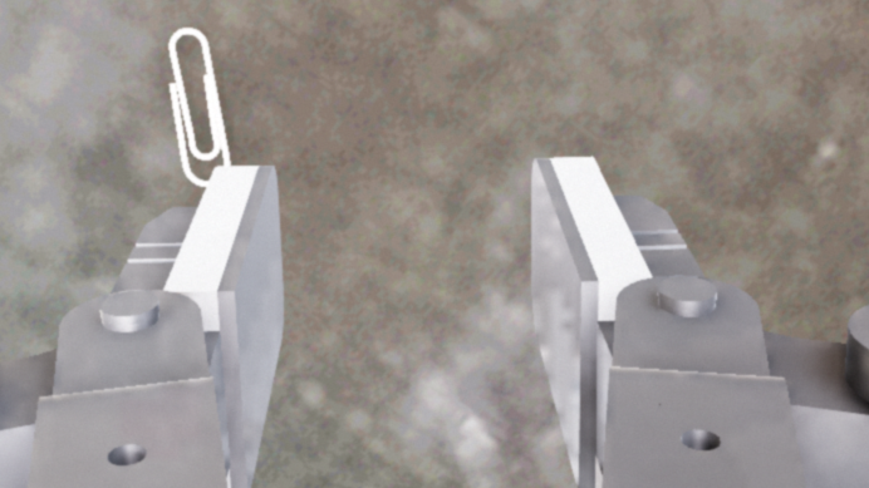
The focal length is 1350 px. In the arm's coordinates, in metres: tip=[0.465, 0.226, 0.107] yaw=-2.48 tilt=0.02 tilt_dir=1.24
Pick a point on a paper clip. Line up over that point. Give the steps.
Paper clip: at (214, 107)
Where the gripper would land: (407, 62)
Error right in the picture ≈ -0.034 m
Error up in the picture ≈ -0.006 m
Picture right, in the arm's axes = (cos(yaw), sin(yaw)) = (cos(-2.48), sin(-2.48)) = (-0.789, -0.614)
Picture up, in the arm's axes = (-sin(yaw), cos(yaw)) = (0.614, -0.789)
Move = error right · picture right + error up · picture up = -0.034 · (-0.789, -0.614) + (-0.006) · (0.614, -0.789) = (0.023, 0.026) m
Target = tip + move = (0.465, 0.226) + (0.023, 0.026) = (0.488, 0.252) m
Distance to move = √(0.023² + 0.026²) = 0.035 m
Lined up already (within 0.02 m)? 0.035 ≥ 0.02, so no
